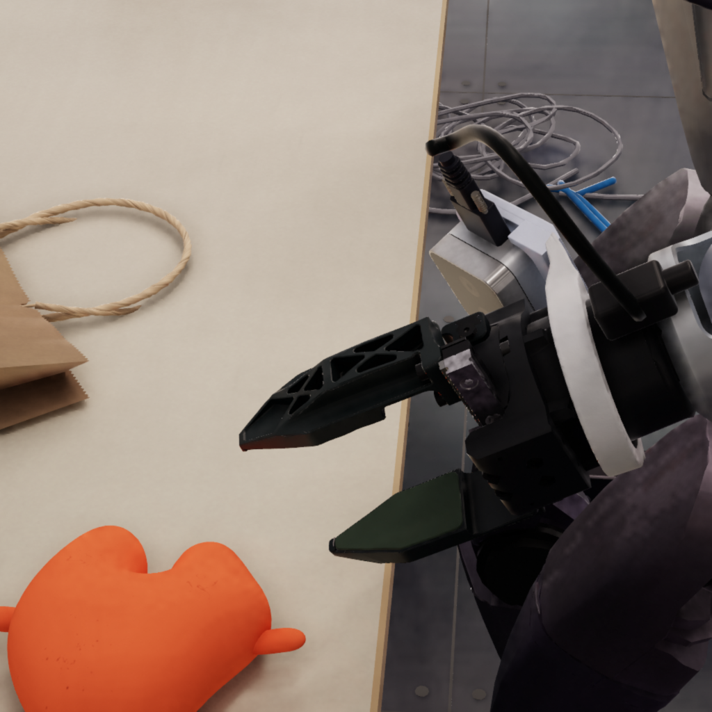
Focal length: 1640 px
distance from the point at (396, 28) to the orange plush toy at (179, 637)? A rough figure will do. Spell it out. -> Twenty-two inches
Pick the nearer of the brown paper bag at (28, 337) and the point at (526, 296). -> The point at (526, 296)
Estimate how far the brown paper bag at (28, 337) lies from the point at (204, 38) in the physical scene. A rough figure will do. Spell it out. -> Thirteen inches
